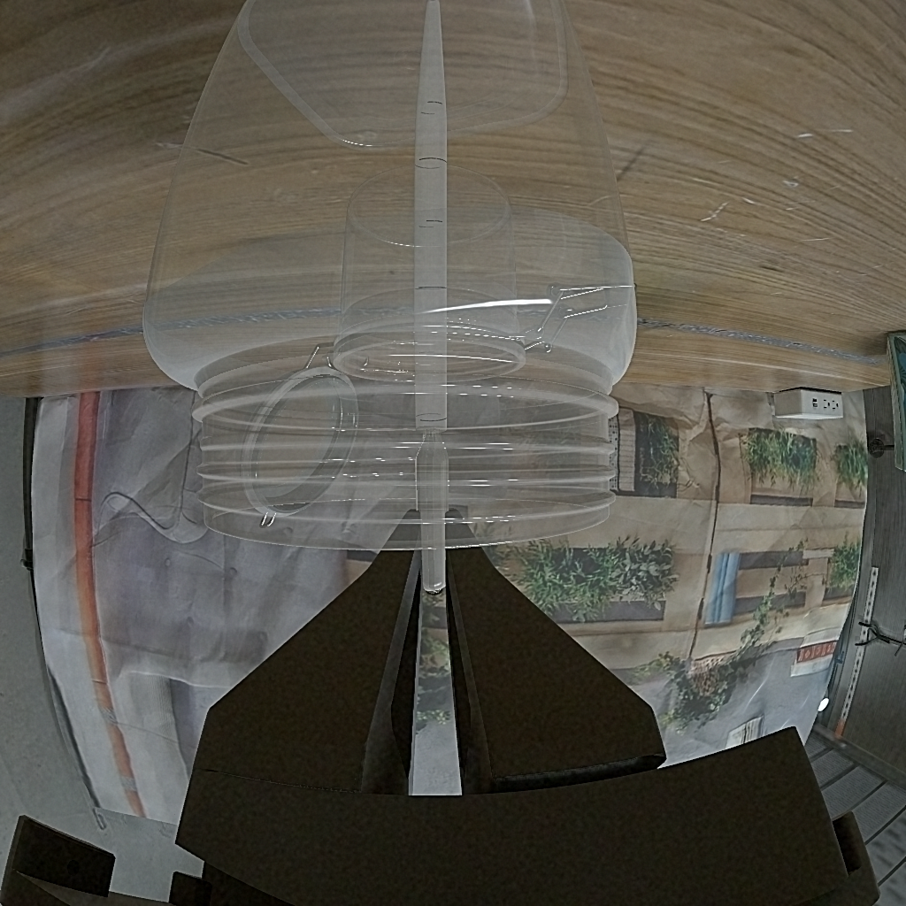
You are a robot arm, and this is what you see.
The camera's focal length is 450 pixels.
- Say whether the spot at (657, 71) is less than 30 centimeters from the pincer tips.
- Yes.
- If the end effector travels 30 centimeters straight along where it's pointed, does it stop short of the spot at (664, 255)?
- No.
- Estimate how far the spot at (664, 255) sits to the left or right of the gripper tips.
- Around 13.2 centimeters to the right.
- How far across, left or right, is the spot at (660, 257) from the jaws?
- My estimate is 13.1 centimeters to the right.
